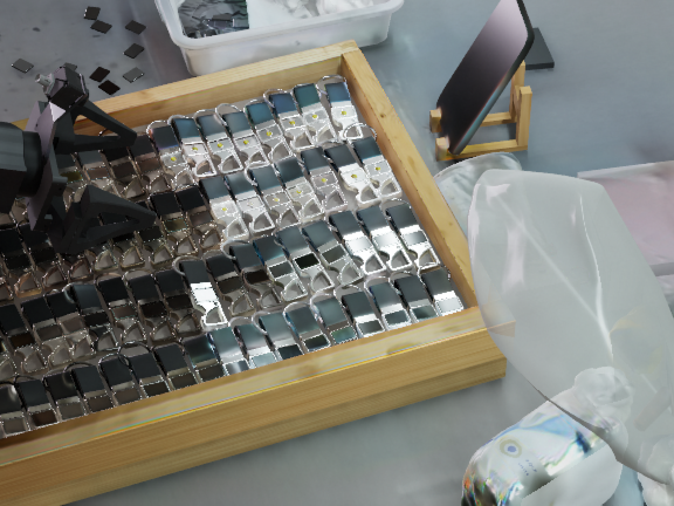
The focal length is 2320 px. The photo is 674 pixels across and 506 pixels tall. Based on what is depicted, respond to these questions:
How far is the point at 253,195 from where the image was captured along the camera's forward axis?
6.961ft

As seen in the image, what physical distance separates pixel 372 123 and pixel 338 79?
8.4 cm

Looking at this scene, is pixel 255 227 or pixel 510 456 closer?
pixel 510 456

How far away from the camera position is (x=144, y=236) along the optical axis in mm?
2086

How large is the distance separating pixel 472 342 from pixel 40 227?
383 mm

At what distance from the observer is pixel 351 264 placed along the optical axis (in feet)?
6.77

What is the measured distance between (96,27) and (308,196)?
1.245 ft

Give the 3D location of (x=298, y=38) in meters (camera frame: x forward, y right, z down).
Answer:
(2.313, -0.038, -0.214)

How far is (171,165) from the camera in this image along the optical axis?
214.7 cm

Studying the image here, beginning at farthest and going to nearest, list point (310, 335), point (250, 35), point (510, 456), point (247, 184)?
point (250, 35)
point (247, 184)
point (310, 335)
point (510, 456)

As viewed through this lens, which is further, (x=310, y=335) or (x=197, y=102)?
(x=197, y=102)

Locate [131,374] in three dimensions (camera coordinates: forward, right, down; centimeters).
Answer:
(198.2, -17.6, 10.4)

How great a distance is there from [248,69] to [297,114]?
6.8 centimetres

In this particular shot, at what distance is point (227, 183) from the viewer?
2.13 metres

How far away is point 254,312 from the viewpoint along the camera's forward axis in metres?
2.02

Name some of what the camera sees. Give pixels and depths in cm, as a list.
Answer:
- phone (507,32): 217.0 cm

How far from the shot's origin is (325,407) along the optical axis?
6.487 feet

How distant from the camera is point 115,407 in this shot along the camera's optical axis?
1.92m
